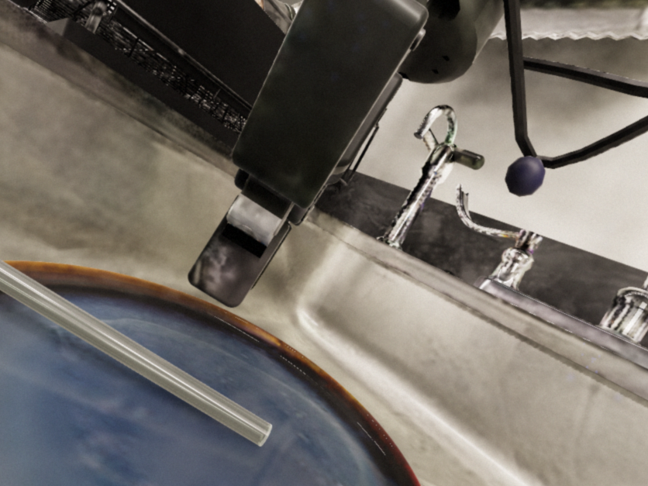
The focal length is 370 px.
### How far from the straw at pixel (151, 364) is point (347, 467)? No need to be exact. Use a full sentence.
Point (347, 467) and the straw at pixel (151, 364) sit about 0.11 m from each other.

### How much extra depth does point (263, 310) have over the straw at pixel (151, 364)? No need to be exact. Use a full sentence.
How much farther point (263, 310) is than the straw at pixel (151, 364) from the camera: 0.23 m.

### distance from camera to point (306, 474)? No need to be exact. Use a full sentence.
The range from the camera to point (306, 474) is 0.15 m.

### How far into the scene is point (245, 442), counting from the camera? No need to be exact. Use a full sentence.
From where the picture was taken, point (245, 442) is about 0.15 m away.

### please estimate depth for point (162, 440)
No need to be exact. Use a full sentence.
The depth at point (162, 440) is 0.13 m.

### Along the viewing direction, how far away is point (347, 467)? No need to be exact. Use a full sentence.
The depth at point (347, 467) is 0.17 m.

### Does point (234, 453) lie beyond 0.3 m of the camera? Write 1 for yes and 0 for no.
0

